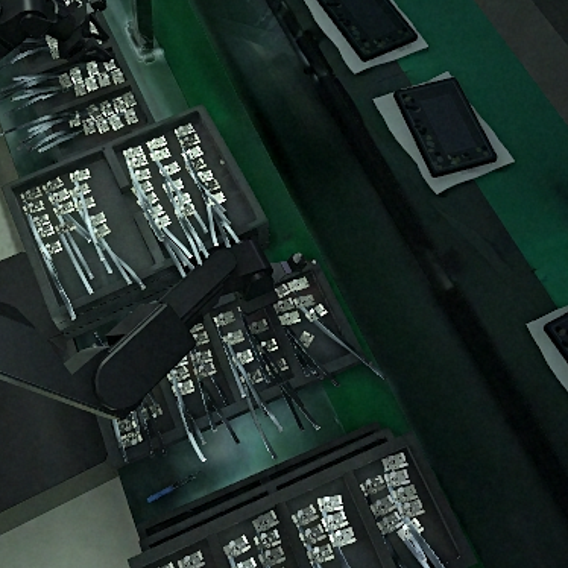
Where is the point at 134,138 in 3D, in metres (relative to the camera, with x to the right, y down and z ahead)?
(-0.298, -0.289, 1.511)

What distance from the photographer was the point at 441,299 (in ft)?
5.035

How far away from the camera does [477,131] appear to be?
5.446 feet

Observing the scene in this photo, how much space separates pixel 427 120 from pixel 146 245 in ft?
2.232

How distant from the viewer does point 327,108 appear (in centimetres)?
168.4

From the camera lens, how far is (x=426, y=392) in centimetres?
144.0

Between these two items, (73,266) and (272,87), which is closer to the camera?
(73,266)

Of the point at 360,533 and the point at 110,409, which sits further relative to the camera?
the point at 360,533

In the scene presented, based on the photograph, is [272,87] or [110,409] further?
[272,87]

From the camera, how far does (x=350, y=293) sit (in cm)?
151.1

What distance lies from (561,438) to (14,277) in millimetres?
1375

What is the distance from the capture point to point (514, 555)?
4.388ft

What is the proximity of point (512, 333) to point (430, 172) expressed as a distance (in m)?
0.375

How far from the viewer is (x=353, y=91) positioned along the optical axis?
1.710 m

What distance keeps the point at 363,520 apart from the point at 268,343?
0.371 meters

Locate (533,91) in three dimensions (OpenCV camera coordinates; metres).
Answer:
(0.573, -0.440, 1.732)

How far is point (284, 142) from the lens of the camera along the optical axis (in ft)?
5.393
